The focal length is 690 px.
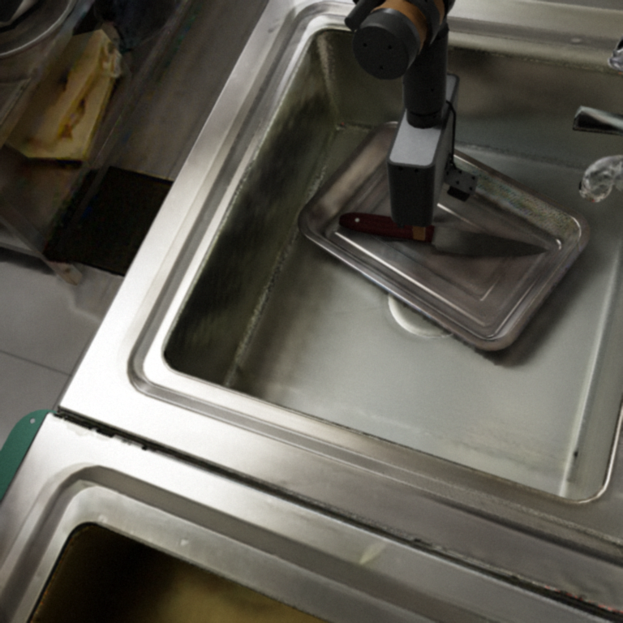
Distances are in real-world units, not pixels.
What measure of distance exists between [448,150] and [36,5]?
0.424 metres

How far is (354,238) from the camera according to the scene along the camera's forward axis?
2.808ft

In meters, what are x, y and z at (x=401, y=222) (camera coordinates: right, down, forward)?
(0.096, -0.094, 0.724)

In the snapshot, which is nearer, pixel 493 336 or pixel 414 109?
pixel 414 109

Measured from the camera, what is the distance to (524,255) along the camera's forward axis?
80.5 cm

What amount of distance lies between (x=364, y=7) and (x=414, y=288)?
1.162 feet

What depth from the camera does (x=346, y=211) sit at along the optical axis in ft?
2.873

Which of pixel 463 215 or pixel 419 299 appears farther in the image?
pixel 463 215

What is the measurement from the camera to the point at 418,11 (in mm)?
544

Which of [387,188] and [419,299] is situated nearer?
[419,299]

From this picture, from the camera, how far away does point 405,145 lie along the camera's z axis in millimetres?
670

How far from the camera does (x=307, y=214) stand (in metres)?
0.846

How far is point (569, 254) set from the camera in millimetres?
762

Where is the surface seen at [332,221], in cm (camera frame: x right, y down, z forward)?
(2.6, -11.5, 87.3)

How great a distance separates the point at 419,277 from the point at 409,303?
0.193 feet

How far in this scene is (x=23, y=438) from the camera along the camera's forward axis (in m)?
1.398

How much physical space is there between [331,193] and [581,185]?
0.431 metres
